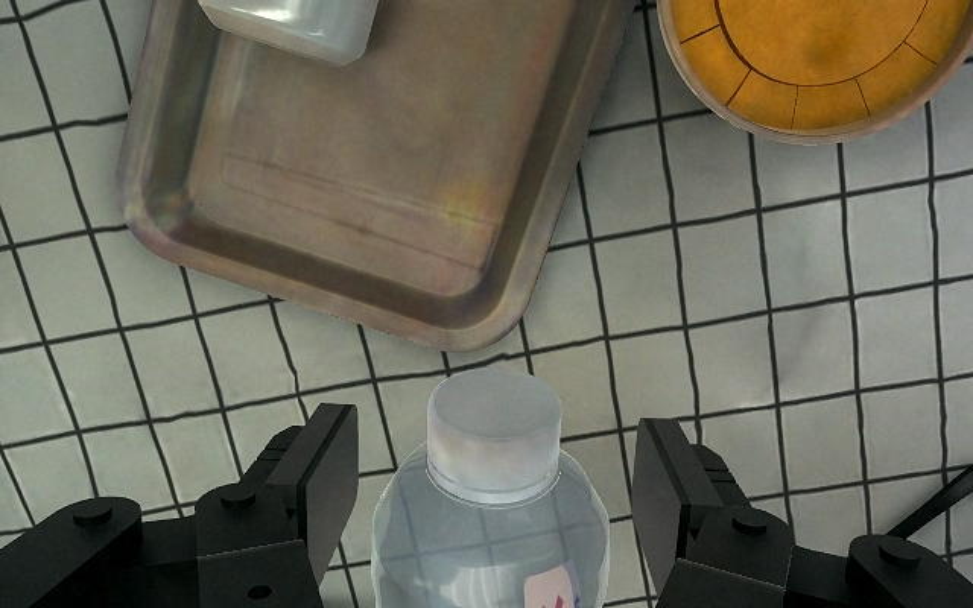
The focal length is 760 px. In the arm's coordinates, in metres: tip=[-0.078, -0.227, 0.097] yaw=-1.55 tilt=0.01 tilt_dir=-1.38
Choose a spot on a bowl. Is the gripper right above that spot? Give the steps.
Bowl: at (958, 50)
Spot straight below the gripper: (496, 446)
Offset right in the image ≈ 0.159 m
Offset up in the image ≈ 0.095 m
Image right, in the arm's axes = (cos(yaw), sin(yaw)) = (cos(-1.55), sin(-1.55)) = (0.021, -1.000)
Image up, in the arm's axes = (-sin(yaw), cos(yaw)) = (1.000, 0.021)
Move = offset right * image right + offset up * image up = 0.159 * (0.021, -1.000) + 0.095 * (1.000, 0.021) = (0.098, -0.157) m
Target = tip + move = (-0.078, -0.227) + (0.098, -0.157) = (0.020, -0.384) m
Distance to move = sqrt(0.098^2 + (-0.157)^2) = 0.185 m
Lined up (within 0.02 m)? 0.185 >= 0.02, so no
